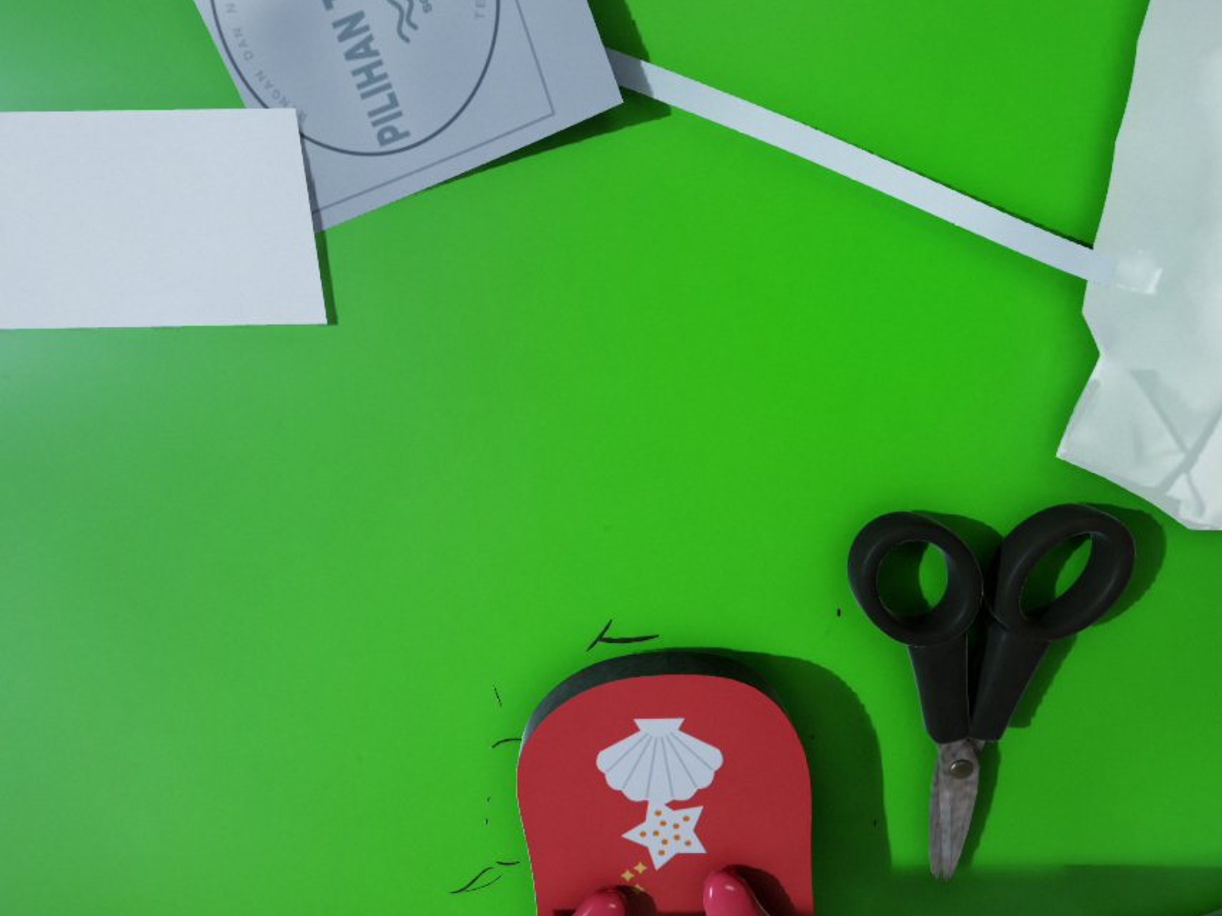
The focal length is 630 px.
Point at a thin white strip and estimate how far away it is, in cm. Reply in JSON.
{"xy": [1098, 267], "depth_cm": 10.9}
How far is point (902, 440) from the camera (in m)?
0.12
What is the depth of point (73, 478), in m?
0.13
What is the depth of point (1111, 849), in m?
0.15
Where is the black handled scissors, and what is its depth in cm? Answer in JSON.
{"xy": [1009, 649], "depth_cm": 12.9}
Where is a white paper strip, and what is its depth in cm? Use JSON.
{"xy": [226, 239], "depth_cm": 11.3}
